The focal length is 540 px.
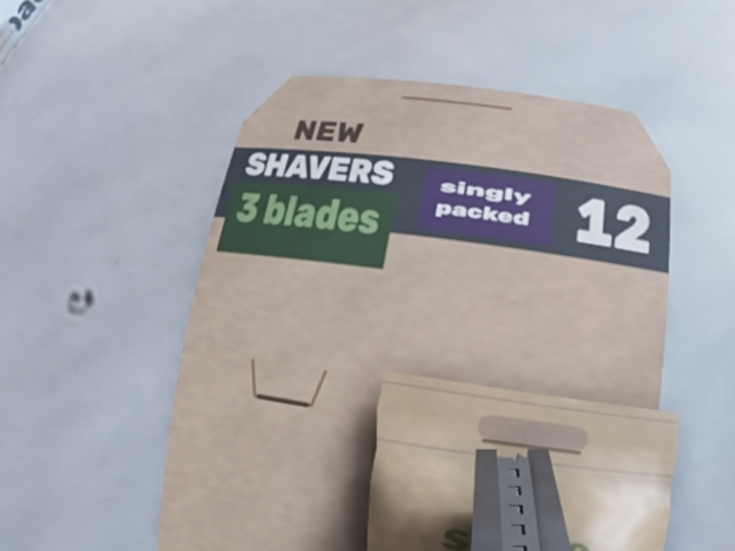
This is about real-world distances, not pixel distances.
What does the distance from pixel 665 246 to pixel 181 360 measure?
121 mm

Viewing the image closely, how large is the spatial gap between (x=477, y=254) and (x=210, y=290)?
66mm

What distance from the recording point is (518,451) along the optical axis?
0.336ft

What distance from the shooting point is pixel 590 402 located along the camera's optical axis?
0.343ft

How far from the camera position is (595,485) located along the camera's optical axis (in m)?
0.095

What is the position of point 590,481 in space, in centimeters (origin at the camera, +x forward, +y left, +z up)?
(9.6, -4.4, -4.1)

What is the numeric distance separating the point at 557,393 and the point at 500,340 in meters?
0.017

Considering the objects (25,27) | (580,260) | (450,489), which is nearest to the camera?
(450,489)

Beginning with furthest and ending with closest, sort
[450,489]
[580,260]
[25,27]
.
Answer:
[25,27], [580,260], [450,489]

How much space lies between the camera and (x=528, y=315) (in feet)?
0.381

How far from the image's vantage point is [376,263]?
0.126 metres

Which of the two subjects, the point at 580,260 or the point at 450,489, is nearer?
the point at 450,489

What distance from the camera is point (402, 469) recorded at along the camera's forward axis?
0.102 metres

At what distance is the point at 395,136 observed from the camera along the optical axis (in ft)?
0.442

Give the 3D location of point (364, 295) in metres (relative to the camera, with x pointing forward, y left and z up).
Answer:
(0.124, 0.001, -0.005)

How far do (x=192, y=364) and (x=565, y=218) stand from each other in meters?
0.096

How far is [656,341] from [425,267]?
0.056m

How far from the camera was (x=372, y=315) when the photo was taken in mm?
122

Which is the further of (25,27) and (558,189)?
(25,27)

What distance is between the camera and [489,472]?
81mm

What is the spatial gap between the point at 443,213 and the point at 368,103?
0.125 ft

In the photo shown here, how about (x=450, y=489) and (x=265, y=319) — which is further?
(x=265, y=319)

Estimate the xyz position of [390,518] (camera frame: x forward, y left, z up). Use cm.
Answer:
(9.6, -0.3, -4.6)
